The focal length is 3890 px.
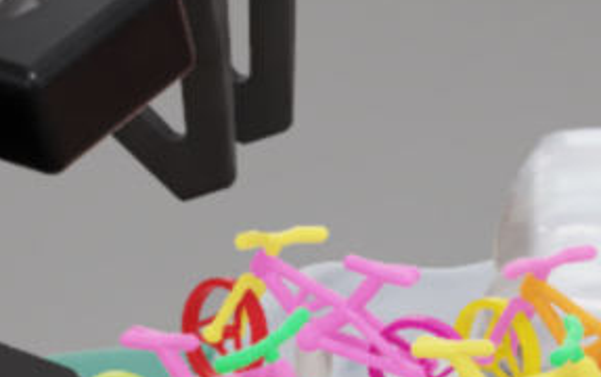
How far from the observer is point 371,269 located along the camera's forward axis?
95.9 centimetres

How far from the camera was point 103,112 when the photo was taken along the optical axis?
0.702m

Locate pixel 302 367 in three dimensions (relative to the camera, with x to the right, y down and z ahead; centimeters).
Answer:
(0.1, 4.5, 97.4)

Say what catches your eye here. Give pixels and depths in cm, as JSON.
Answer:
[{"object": "pink toy bicycle", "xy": [315, 365], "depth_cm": 97.2}]

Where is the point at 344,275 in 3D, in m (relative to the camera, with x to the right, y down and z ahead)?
(0.015, 0.030, 1.349)

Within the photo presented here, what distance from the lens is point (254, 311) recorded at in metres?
0.976

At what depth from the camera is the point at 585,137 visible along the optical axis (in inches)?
47.27

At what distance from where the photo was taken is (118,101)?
0.704 meters

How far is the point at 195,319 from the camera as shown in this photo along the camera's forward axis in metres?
0.995

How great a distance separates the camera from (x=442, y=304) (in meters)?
1.344

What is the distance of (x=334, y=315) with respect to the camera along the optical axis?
968 mm
